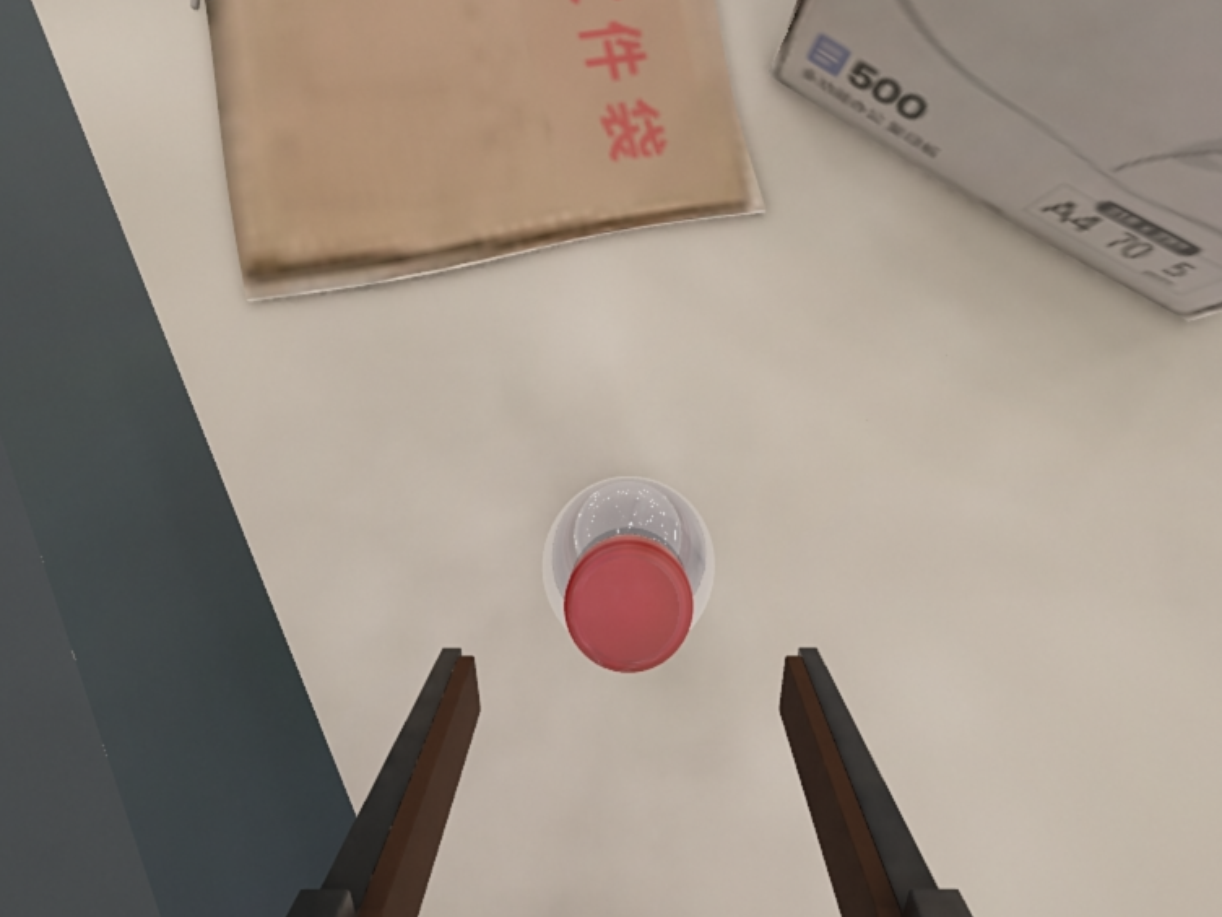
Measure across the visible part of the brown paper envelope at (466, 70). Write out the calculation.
True size: about 34.8 cm
Endpoints: (217, 106), (721, 34)
Size in the image = sqrt((721 - 217)^2 + (106 - 34)^2) = 509 px
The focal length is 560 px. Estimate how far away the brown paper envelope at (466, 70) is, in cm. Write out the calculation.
Distance from the camera = focal length * true size / size in the image = 560 * 34.8 / 509 = 38.3 cm
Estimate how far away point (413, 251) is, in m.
0.372
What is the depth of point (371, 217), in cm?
37.5
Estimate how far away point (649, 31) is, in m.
0.389
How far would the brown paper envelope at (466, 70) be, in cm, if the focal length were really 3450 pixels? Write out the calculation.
Distance from the camera = focal length * true size / size in the image = 3450 * 34.8 / 509 = 235.9 cm
